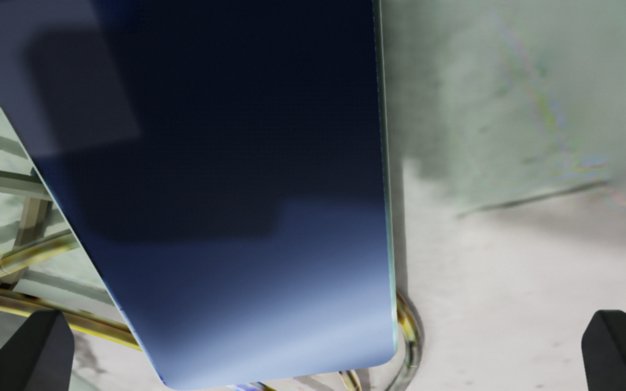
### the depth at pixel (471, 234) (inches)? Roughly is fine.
8 in.

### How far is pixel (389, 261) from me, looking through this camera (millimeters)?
186 mm.

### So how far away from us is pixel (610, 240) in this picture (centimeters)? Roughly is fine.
20 cm.

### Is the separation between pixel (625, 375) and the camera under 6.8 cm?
No.

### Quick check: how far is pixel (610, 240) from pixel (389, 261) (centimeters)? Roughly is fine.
7 cm.

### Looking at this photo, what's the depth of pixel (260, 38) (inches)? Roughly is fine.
5 in.

